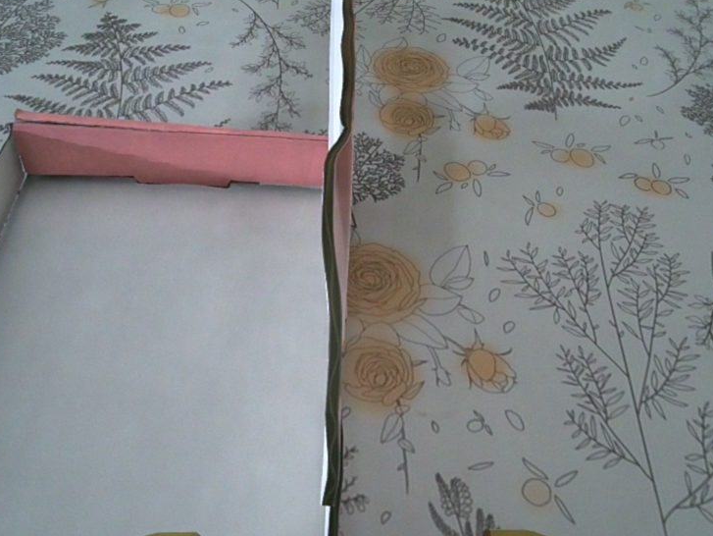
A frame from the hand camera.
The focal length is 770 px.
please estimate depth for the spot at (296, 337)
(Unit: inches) 10.7 inches or so.
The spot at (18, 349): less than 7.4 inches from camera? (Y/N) N
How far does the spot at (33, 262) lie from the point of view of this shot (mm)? 285 millimetres.
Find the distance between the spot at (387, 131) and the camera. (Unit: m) Depth: 0.359 metres.
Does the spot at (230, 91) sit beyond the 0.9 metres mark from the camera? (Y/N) N
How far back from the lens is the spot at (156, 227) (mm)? Close to 302 millimetres.
